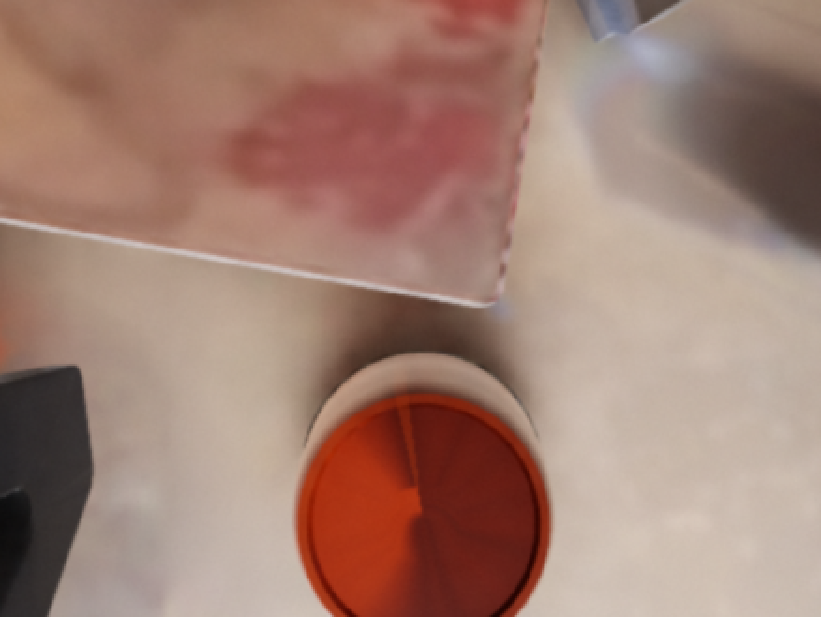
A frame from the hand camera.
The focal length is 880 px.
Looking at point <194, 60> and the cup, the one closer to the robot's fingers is the cup.
